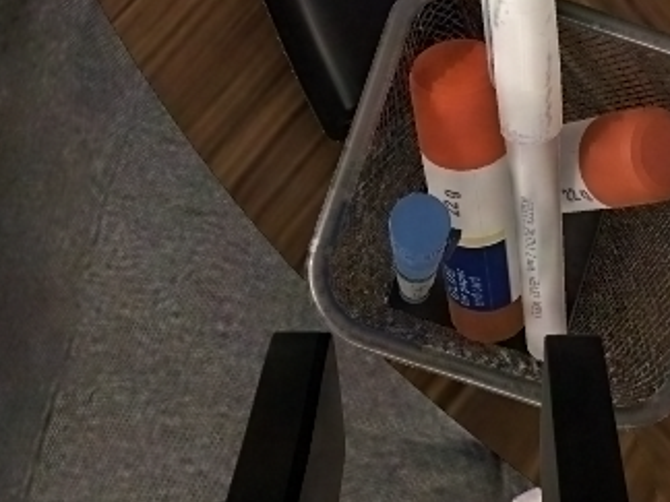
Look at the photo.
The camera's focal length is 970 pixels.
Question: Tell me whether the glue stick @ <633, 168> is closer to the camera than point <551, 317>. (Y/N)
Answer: Y.

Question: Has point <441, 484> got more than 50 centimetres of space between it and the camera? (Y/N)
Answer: Y.

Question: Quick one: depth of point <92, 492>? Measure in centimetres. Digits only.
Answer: 82.5

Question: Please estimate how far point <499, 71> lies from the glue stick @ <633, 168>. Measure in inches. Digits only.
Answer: 1.8

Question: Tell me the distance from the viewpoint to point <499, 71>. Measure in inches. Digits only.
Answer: 9.5

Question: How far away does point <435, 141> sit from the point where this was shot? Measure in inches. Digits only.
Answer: 10.2

